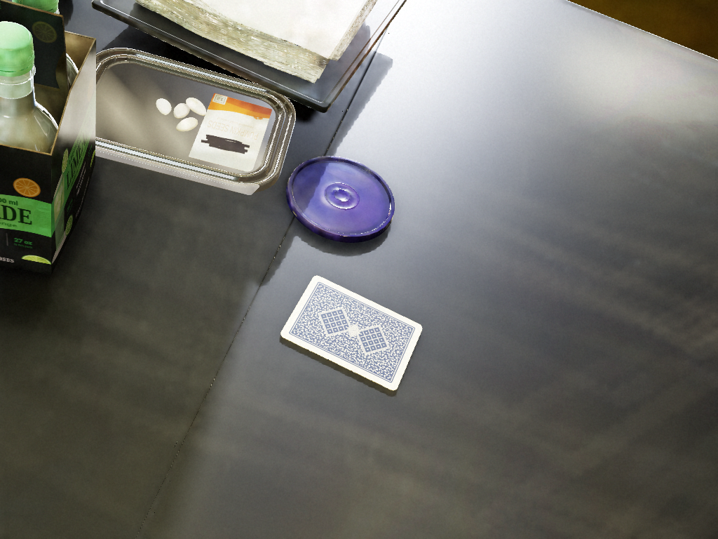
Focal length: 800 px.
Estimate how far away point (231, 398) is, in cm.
51.5
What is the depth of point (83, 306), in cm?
53.0
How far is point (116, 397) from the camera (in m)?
0.50
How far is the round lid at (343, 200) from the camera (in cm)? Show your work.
Real size ~ 8.9 cm
Edges: (287, 181), (393, 217)
Size in the image = sqrt((393 - 287)**2 + (217 - 181)**2) = 112 px
Depth = focal length * real size / size in the image = 800 * 8.9 / 112 = 63.6 cm
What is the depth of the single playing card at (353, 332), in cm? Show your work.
Real size ~ 8.9 cm
Edges: (296, 304), (409, 359)
Size in the image = sqrt((409 - 296)**2 + (359 - 304)**2) = 126 px
Depth = focal length * real size / size in the image = 800 * 8.9 / 126 = 56.5 cm
